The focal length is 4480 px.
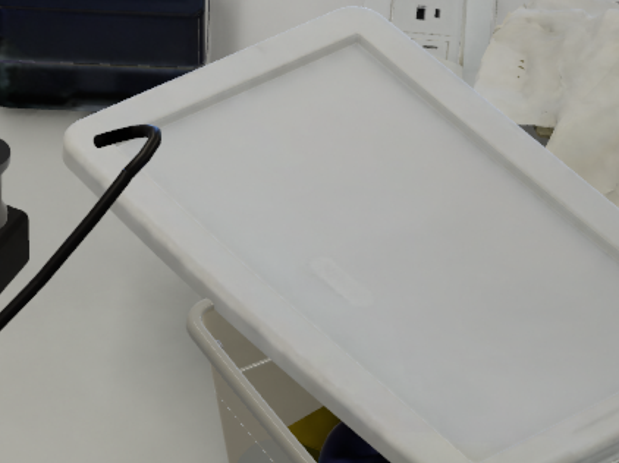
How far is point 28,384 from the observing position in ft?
7.540

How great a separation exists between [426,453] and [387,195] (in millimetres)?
194

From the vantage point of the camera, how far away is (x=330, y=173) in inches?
88.80

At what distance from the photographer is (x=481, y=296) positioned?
2191mm

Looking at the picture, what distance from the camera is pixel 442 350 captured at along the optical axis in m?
2.159

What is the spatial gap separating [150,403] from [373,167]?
168 millimetres

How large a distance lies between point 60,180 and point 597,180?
11.42 inches

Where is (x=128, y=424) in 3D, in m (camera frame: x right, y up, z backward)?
(-0.092, -0.098, -2.280)

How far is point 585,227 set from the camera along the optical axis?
7.320 ft

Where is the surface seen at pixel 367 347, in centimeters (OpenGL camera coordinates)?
(2.8, -5.6, -215.8)

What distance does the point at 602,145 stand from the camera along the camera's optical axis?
7.796 feet

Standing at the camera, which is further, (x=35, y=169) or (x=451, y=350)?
(x=35, y=169)

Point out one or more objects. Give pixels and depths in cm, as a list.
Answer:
- crumpled paper towel (593, 91): 239.3 cm
- white bin lid (386, 158): 226.8 cm

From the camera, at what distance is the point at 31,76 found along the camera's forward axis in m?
2.445

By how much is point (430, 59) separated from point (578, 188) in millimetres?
122

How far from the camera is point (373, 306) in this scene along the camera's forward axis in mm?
2181
